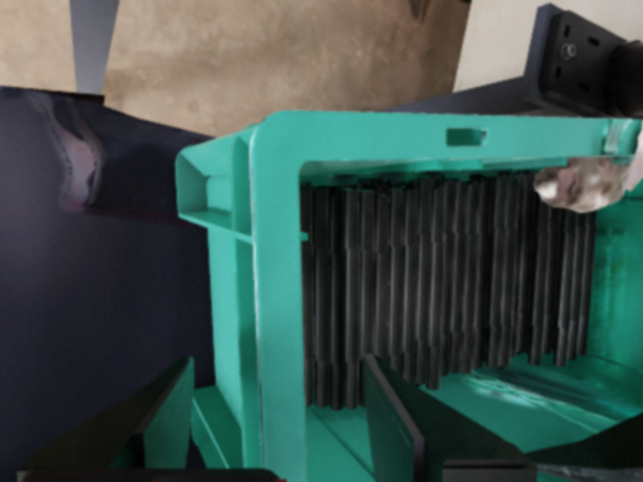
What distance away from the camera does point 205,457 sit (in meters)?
0.299

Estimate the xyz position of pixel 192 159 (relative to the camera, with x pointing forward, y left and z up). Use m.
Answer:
(0.280, 0.079, 0.049)

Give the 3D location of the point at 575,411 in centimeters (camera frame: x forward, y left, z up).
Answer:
(34.0, -17.4, -11.8)

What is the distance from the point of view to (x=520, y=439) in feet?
1.000

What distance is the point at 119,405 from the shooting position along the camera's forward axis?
0.452ft

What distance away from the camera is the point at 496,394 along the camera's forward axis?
0.362 m

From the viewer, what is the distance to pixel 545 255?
1.156 feet

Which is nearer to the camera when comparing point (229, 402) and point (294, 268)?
point (294, 268)

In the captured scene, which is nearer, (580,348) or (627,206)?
(627,206)

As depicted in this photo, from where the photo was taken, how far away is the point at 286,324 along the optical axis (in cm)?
16.9

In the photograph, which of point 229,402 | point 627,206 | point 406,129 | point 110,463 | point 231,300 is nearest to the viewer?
point 110,463

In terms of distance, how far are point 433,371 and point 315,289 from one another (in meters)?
0.103

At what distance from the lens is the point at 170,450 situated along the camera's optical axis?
14.7 centimetres

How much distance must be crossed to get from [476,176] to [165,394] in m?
0.278

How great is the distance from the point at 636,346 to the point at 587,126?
0.198 meters

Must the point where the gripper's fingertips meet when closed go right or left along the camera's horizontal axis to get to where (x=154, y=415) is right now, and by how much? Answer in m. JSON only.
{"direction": "left", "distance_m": 0.031}

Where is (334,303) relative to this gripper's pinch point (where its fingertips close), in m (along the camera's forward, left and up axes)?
(0.099, -0.024, 0.021)

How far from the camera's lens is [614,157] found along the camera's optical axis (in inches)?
10.35

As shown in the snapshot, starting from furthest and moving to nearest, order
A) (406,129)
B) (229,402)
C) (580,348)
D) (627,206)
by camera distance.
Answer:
(580,348), (627,206), (229,402), (406,129)

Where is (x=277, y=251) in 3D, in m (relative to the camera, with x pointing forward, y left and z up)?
(0.164, 0.016, -0.004)

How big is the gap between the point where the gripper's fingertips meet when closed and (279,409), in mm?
17

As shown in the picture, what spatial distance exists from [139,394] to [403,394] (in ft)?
0.276

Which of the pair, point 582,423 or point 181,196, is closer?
point 181,196

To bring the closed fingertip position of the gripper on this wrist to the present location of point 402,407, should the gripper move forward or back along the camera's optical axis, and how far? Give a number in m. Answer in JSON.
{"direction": "back", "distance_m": 0.046}

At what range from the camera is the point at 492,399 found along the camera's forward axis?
354 millimetres

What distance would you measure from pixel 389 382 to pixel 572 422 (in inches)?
8.85

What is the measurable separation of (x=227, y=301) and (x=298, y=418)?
10.9cm
